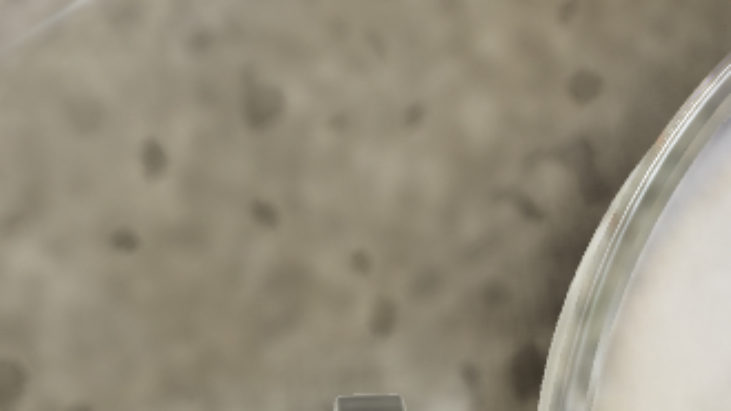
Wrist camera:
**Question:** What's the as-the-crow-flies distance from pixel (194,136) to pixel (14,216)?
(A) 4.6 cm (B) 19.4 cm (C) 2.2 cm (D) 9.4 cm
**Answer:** (C) 2.2 cm

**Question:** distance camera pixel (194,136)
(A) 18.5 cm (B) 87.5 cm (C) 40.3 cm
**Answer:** (A) 18.5 cm

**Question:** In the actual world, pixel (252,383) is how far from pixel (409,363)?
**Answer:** 1.9 cm.

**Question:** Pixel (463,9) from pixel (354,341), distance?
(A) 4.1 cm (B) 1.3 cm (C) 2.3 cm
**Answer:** (A) 4.1 cm

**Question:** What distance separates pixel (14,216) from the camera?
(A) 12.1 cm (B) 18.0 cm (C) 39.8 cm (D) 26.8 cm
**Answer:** (B) 18.0 cm

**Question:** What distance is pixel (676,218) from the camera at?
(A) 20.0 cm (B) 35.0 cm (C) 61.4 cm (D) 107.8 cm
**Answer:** (A) 20.0 cm

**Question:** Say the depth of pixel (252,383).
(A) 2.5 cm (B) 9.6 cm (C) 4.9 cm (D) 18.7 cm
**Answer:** (D) 18.7 cm

